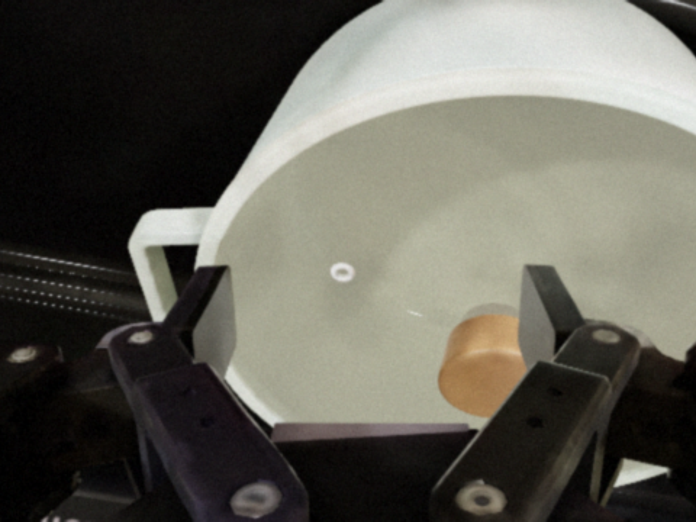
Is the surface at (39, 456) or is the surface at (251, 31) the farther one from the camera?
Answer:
Between the surface at (39, 456) and the surface at (251, 31), the object deeper in the scene is the surface at (251, 31).
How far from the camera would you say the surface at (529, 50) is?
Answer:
The estimated depth of the surface at (529, 50) from the camera is 22.0 cm.
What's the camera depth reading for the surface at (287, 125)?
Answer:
The surface at (287, 125) has a depth from the camera of 24.4 cm.
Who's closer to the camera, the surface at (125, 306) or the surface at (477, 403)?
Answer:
Between the surface at (125, 306) and the surface at (477, 403), the one that comes first in depth is the surface at (477, 403).
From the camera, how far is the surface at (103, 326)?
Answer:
Measured from the camera, the surface at (103, 326) is 46.9 cm away.
